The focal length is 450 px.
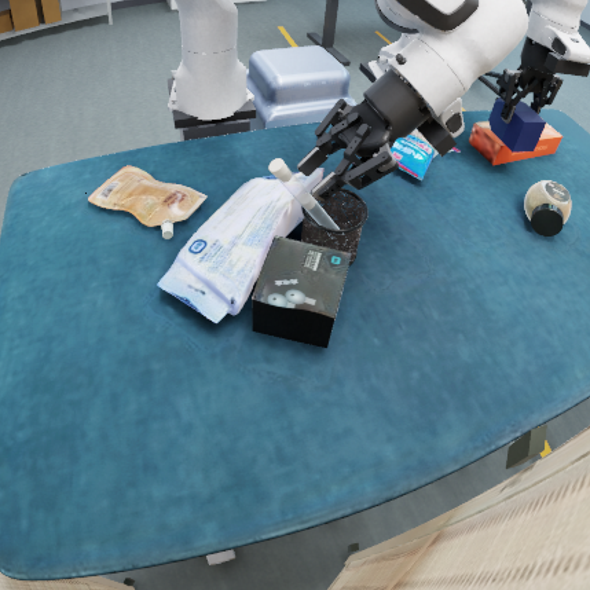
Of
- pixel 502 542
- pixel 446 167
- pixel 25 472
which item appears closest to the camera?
pixel 502 542

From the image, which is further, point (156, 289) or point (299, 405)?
point (156, 289)

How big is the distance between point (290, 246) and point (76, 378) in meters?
0.319

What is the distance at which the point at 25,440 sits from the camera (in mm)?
450

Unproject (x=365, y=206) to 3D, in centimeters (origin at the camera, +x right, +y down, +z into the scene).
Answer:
(9.6, -11.9, 60.0)

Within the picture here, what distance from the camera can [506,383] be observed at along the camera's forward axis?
54.0cm

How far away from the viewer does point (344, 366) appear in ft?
1.798

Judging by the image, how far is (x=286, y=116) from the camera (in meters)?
0.991

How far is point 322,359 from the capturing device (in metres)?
0.552

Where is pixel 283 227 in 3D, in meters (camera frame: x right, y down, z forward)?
(-0.015, -0.090, 0.600)

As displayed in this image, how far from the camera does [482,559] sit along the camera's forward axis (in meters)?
0.315

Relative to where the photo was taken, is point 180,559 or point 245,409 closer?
point 180,559

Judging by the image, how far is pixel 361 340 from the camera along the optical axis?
0.572m

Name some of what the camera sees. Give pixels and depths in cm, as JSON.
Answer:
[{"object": "clear spice jar", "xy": [537, 193], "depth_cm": 70.0}, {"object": "blue block", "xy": [521, 127], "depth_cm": 68.9}, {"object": "orange pouch", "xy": [184, 200], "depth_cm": 68.4}, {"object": "black box", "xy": [278, 308], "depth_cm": 51.4}, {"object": "clear tube", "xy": [296, 183], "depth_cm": 53.0}]

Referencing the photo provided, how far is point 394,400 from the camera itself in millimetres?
522

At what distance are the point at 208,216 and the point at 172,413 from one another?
1.068 feet

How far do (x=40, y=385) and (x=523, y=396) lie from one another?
612 millimetres

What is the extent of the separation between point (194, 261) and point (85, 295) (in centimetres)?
16.9
